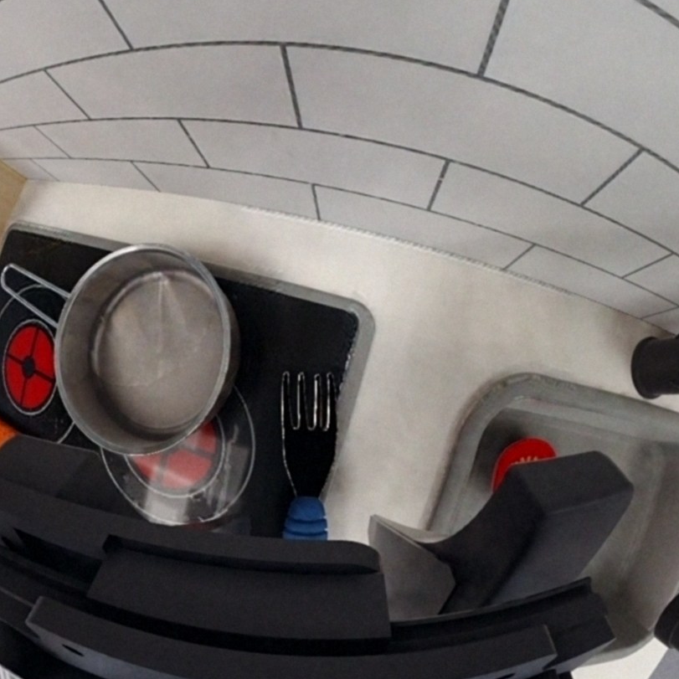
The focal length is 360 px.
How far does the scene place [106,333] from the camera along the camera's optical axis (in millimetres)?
168

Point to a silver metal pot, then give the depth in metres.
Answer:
(170, 351), 0.167 metres

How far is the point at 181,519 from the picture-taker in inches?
6.22

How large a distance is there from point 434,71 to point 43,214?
0.26 m

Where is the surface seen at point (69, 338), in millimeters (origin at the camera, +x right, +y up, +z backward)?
(-136, -1, -148)

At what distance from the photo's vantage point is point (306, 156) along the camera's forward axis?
12.3cm

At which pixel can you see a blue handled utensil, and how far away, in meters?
[306,480], 0.155 meters

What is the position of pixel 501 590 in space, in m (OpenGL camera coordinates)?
(0.026, -0.040, -0.044)

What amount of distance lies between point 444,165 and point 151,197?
0.549ft

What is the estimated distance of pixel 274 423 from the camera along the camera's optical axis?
0.16 meters

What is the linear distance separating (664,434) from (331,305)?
9.48 inches

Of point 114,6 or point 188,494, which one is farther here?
point 188,494

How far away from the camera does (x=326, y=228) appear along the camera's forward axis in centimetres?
17.8

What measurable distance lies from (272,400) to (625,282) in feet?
0.59

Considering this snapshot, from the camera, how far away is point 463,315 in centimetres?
17.1

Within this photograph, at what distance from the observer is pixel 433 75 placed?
7.1 cm

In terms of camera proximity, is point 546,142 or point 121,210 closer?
point 546,142

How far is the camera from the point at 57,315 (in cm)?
17.3

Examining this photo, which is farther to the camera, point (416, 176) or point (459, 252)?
point (459, 252)
